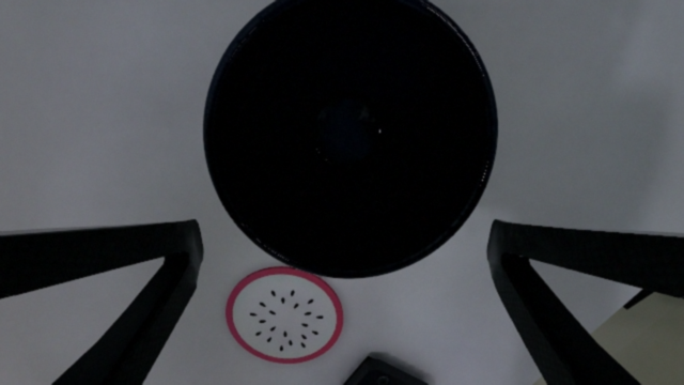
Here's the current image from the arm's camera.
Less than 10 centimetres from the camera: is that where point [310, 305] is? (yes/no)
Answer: no
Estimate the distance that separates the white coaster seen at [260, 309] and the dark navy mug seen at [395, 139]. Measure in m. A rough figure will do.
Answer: 0.17 metres
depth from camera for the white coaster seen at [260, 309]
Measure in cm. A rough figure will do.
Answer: 21 centimetres
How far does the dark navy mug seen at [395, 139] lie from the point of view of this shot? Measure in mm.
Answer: 145 millimetres
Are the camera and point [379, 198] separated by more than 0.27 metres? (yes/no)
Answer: no
